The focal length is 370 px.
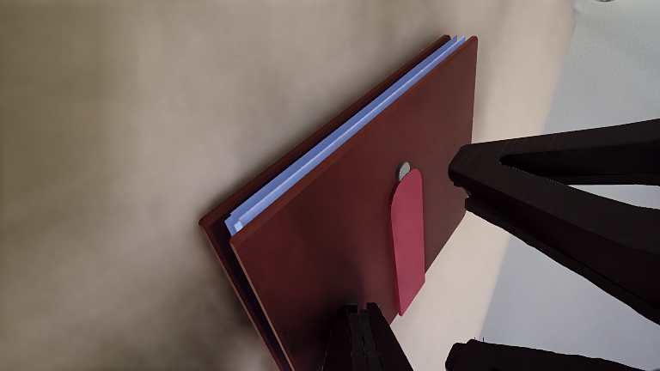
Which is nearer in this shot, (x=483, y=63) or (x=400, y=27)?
(x=400, y=27)

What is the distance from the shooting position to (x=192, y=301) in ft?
0.246

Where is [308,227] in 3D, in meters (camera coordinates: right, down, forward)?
(-0.005, 0.009, 0.077)

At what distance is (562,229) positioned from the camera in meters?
0.061

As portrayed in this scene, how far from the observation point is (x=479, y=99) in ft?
0.575

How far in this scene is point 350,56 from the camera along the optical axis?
0.303ft

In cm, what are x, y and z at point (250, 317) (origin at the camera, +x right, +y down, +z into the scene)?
(-1.9, 3.1, 8.7)

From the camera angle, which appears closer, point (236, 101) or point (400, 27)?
point (236, 101)

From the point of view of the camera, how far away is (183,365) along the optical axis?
0.255 ft

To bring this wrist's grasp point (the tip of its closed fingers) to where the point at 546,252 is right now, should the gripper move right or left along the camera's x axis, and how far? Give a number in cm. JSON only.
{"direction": "right", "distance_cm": 3.1}

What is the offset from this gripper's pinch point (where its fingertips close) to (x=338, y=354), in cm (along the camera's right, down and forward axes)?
(-0.6, -0.1, -2.3)

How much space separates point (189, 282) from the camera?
0.073 meters

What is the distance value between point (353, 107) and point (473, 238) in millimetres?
180

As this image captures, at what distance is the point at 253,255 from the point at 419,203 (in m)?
0.066

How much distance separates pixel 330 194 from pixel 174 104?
3.6cm

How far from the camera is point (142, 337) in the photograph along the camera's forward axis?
6.8cm

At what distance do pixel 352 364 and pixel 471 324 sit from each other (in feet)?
0.926

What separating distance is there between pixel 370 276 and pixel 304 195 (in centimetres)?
4.5

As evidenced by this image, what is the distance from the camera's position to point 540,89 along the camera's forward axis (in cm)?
27.6

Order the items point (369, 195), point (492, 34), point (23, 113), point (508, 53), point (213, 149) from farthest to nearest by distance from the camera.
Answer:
point (508, 53), point (492, 34), point (369, 195), point (213, 149), point (23, 113)

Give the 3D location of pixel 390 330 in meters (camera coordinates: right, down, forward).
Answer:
(0.014, 0.034, 0.086)

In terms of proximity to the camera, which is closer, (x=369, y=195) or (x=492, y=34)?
(x=369, y=195)

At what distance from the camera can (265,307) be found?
7.4 cm

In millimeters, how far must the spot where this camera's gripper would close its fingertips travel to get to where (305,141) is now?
52

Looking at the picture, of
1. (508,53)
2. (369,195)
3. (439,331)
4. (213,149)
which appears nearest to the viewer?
(213,149)

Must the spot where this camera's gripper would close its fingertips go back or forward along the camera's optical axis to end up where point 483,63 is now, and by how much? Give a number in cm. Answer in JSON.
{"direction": "forward", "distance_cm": 6.5}

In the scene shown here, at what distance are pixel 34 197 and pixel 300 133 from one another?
2.00 inches
